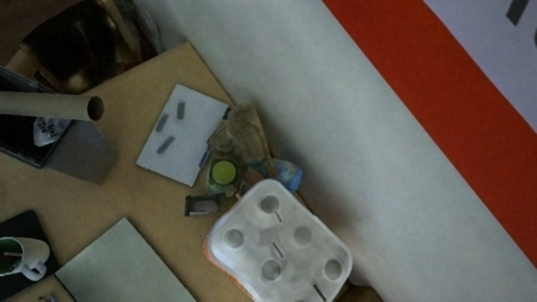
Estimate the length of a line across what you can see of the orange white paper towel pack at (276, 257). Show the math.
Actual size ≈ 23.1 cm
Opposite edges: (245, 292), (315, 216)
Size in pixels = √((315 − 245)² + (292 − 216)²) = 103 px
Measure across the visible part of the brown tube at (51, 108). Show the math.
Actual size ≈ 4.6 cm
Opposite edges: (51, 117), (52, 94)
Size in pixels = √((52 − 51)² + (117 − 94)²) = 23 px
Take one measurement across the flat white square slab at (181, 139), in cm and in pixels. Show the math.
Actual size ≈ 29.6 cm
Opposite edges: (163, 175), (204, 94)
Size in pixels = √((204 − 163)² + (175 − 94)²) = 91 px
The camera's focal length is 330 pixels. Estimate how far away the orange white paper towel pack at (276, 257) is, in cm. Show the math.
Depth = focal length × actual size ÷ size in pixels = 330 × 23.1 ÷ 103 = 74.0 cm
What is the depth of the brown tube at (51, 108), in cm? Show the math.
Depth = focal length × actual size ÷ size in pixels = 330 × 4.6 ÷ 23 = 66.0 cm
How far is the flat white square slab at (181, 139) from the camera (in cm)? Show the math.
Depth = focal length × actual size ÷ size in pixels = 330 × 29.6 ÷ 91 = 107.3 cm
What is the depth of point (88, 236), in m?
0.950
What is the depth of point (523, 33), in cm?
28.4
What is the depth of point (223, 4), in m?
0.764
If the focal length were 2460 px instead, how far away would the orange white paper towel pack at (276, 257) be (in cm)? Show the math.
Depth = focal length × actual size ÷ size in pixels = 2460 × 23.1 ÷ 103 = 551.7 cm
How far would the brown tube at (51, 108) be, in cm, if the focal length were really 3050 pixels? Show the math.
Depth = focal length × actual size ÷ size in pixels = 3050 × 4.6 ÷ 23 = 610.0 cm
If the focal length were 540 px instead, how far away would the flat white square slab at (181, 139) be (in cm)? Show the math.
Depth = focal length × actual size ÷ size in pixels = 540 × 29.6 ÷ 91 = 175.6 cm
